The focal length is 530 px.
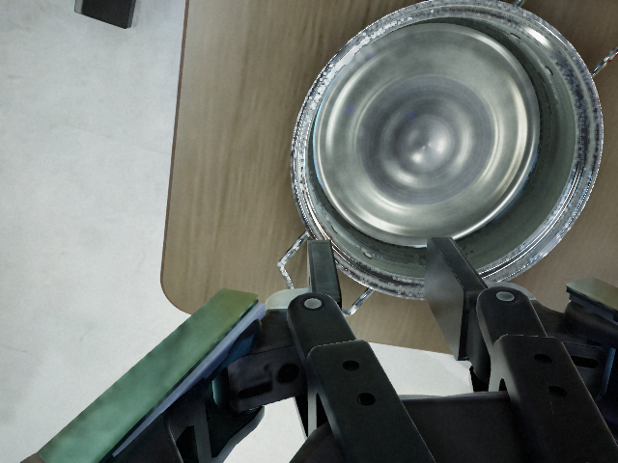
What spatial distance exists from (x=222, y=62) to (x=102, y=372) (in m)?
1.060

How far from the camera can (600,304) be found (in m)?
0.115

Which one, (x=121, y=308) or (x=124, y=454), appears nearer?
(x=124, y=454)

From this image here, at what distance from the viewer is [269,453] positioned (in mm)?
1196

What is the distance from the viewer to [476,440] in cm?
8.7

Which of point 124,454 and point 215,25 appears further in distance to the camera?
point 215,25

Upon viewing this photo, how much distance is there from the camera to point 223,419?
0.398 feet

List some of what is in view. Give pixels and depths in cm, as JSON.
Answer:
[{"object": "silver pot", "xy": [432, 156], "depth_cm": 20.0}]

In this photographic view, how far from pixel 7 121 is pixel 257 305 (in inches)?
37.20

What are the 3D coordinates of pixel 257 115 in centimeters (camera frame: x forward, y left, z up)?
(19.4, 1.9, 4.2)

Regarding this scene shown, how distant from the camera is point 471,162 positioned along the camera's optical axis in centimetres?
20.1

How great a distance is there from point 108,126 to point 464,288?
34.58 inches

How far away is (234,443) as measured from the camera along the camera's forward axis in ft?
0.386

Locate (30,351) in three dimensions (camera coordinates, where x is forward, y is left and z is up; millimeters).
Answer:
(1083, 565, -244)

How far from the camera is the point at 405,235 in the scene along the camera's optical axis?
0.213 m

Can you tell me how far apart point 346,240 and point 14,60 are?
869 millimetres

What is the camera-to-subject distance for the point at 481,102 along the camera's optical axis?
192mm

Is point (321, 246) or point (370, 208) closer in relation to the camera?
point (321, 246)
